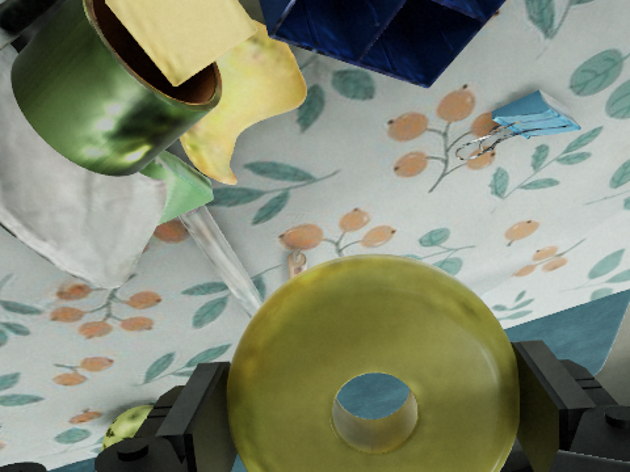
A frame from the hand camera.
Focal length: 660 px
The estimated depth of the surface at (334, 30) from the camera is 22.1 centimetres.
Straight-line distance, the clear plastic tube located at (235, 269) to the blue binder clip located at (524, 122): 18.2 centimetres.
The distance between the camera and the clear plastic tube located at (235, 269) comes out to 39.0 centimetres.
Between the blue binder clip located at (524, 122) and the yellow green disc located at (299, 336), the one more in the foreground is the yellow green disc.
Of the pair the surface at (469, 325) and the surface at (537, 294), the one farther out is the surface at (537, 294).
The 3D distance between the surface at (617, 205) and the yellow green disc located at (299, 336) comes to 38.3 centimetres.
In camera coordinates, the surface at (355, 147) has a depth of 33.9 centimetres.
The camera is separated from the surface at (617, 205) by 45.1 centimetres.
